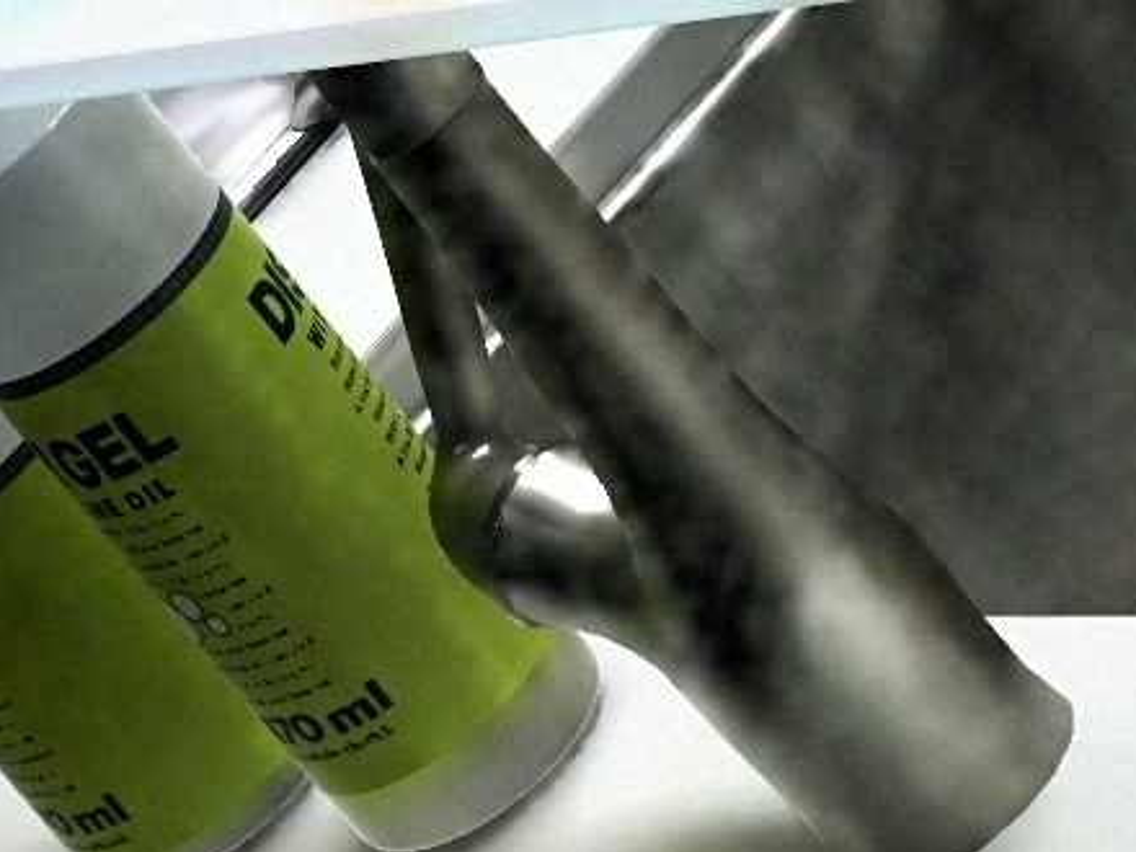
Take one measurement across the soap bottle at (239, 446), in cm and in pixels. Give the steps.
Real span ≈ 6.2 cm
Opposite edges: (116, 548), (354, 353)
Span in the image = sqrt((354 - 116)^2 + (548 - 353)^2) = 308 px
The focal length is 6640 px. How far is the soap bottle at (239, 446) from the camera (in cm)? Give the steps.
Distance = focal length * real span / span in the image = 6640 * 6.2 / 308 = 133.7 cm
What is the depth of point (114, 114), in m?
1.295
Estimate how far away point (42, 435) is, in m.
1.315
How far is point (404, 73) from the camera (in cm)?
115.6
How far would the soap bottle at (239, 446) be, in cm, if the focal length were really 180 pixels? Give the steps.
Distance = focal length * real span / span in the image = 180 * 6.2 / 308 = 3.6 cm
